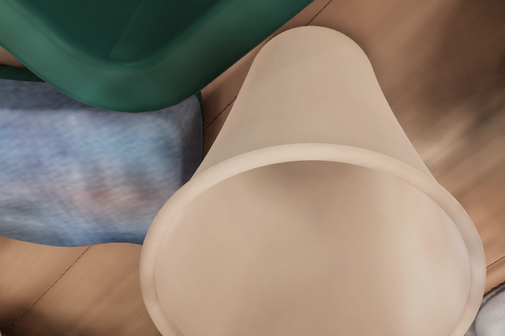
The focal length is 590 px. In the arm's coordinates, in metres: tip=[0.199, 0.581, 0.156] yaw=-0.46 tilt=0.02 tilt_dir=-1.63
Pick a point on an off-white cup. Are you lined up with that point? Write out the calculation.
Off-white cup: pixel (380, 280)
Spot straight below the gripper: (315, 58)
Gap right in the image ≈ 0.021 m
Gap up in the image ≈ -0.043 m
Image right, in the arm's axes = (cos(yaw), sin(yaw)) = (cos(-0.46), sin(-0.46)) = (0.896, -0.444)
Image up, in the arm's axes = (-sin(yaw), cos(yaw)) = (0.444, 0.896)
Move = gap right × image right + gap up × image up = 0.021 × (0.896, -0.444) + (-0.043) × (0.444, 0.896) = (0.000, -0.048) m
New position = tip + move = (0.199, 0.581) + (0.000, -0.048) = (0.199, 0.533) m
Distance to move = √(0.000² + (-0.048)²) = 0.048 m
Lined up (within 0.02 m)? 0.048 ≥ 0.02, so no
